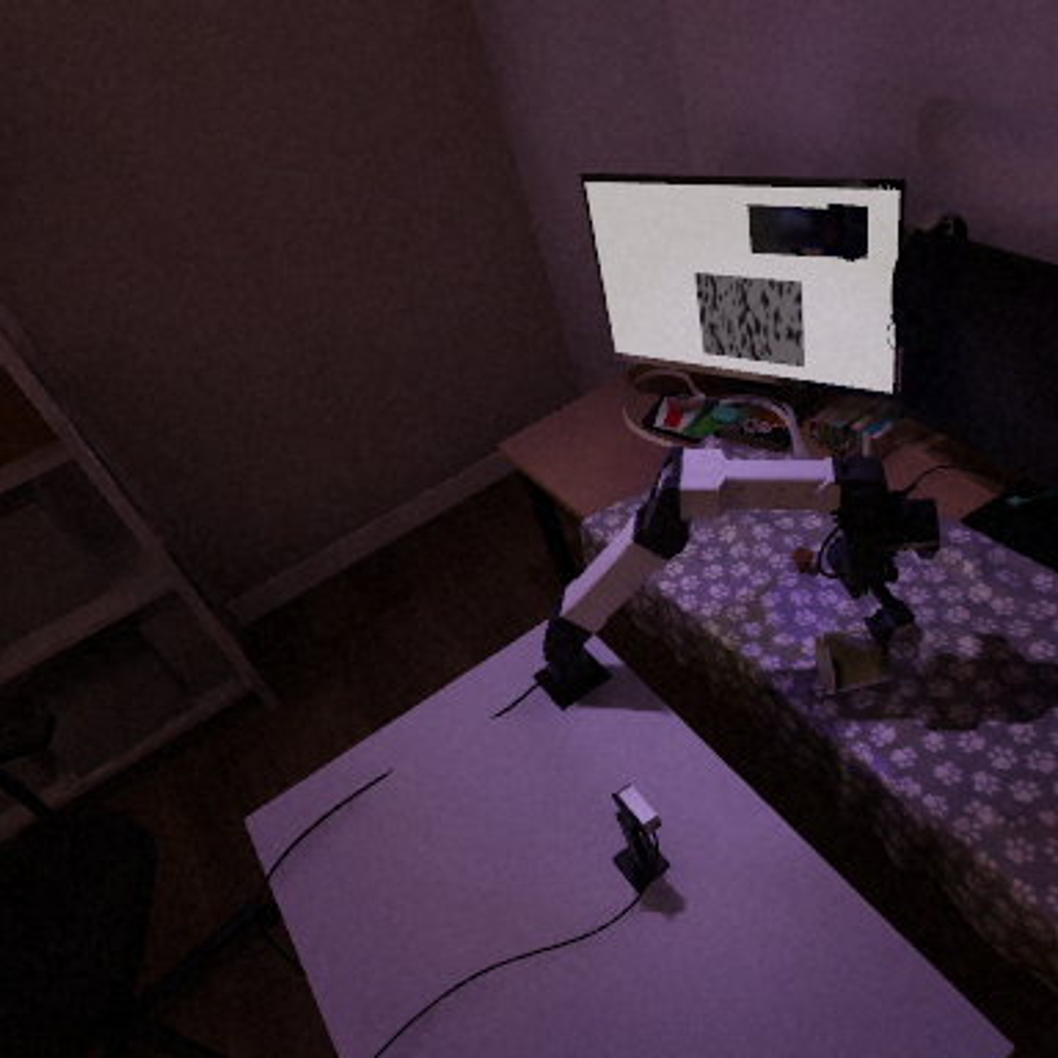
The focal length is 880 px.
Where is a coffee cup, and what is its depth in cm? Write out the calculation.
Position in the image: (861, 665)
Opposite edges: (846, 631), (860, 685)
Size in the image = √((860 - 846)² + (685 - 631)²) = 56 px
Actual size ≈ 7.9 cm
Distance from the camera = focal length × actual size / size in the image = 880 × 7.9 / 56 = 124.1 cm
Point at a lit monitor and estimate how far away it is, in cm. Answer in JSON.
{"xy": [756, 312], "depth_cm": 163.1}
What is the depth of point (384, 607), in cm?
277.9
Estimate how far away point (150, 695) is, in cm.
237.1
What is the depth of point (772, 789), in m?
2.034
